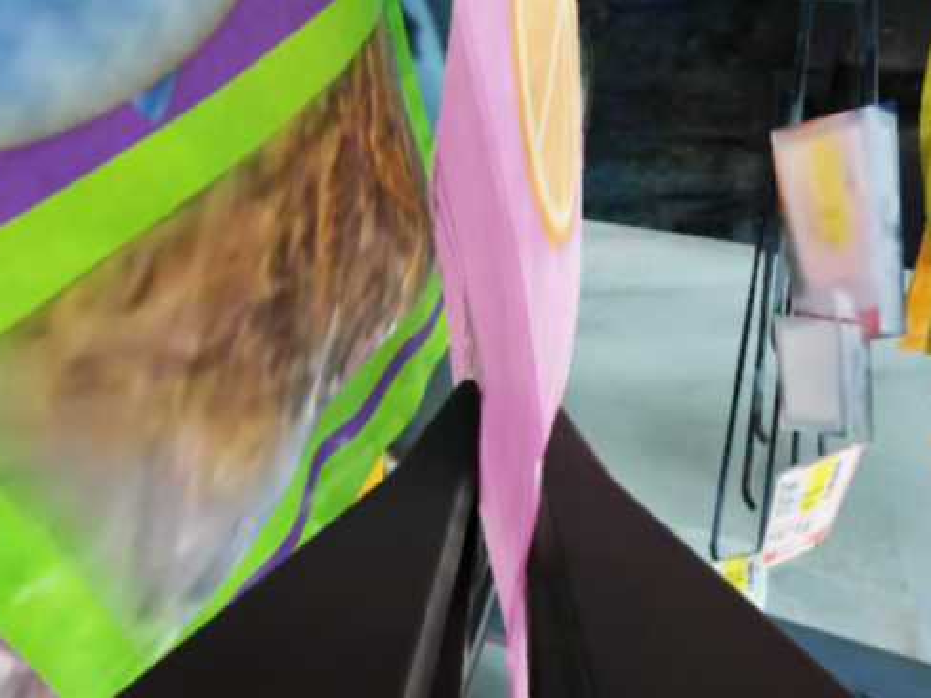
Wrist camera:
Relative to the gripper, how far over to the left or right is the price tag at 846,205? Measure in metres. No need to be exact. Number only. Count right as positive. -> +0.11
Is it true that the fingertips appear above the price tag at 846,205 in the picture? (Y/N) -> N
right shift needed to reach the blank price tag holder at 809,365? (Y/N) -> Y
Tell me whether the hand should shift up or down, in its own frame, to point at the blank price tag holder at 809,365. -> down
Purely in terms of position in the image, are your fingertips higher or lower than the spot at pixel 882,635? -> higher
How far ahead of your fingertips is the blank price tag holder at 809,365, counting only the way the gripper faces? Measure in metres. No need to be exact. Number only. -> 0.17
